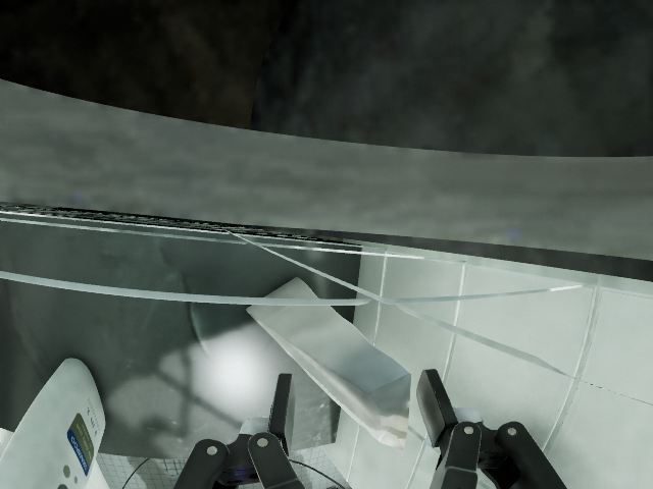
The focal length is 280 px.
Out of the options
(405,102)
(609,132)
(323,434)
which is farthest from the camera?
(323,434)

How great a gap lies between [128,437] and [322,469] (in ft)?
5.54

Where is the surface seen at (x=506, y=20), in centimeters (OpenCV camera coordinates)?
(10.9, -13.6, 10.9)

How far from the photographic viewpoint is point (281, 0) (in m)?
1.09

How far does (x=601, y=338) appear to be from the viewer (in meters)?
0.07

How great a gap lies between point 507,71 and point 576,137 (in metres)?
0.06

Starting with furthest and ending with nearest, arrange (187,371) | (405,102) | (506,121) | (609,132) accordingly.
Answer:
1. (405,102)
2. (187,371)
3. (506,121)
4. (609,132)

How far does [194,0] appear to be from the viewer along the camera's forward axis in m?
0.91

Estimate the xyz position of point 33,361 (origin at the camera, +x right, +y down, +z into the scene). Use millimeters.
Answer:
(-235, 94, 125)

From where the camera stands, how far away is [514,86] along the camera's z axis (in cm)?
11.5

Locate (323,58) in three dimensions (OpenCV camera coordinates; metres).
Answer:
(-0.004, -0.290, 0.376)

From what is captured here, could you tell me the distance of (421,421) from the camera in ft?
0.50

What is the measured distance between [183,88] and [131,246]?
1.15 meters

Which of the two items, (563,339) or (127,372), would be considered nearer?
(563,339)

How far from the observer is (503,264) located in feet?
0.39

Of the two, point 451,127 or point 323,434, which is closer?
point 451,127

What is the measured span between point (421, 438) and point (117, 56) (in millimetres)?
1528

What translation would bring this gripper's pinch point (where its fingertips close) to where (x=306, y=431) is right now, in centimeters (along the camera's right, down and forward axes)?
(-3.5, 11.0, 9.5)

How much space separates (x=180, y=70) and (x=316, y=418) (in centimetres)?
132.2

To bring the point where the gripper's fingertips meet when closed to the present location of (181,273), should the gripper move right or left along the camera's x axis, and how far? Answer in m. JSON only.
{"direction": "left", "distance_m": 0.118}

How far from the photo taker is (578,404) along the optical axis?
0.230ft

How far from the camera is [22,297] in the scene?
4.83 inches

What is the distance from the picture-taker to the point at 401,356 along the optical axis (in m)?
0.18

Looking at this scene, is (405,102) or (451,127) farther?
(405,102)

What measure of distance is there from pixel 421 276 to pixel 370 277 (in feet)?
0.19

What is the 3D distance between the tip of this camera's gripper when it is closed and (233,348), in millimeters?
108

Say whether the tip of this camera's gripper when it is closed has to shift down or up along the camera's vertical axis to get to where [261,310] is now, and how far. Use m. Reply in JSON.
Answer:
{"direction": "up", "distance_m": 0.024}
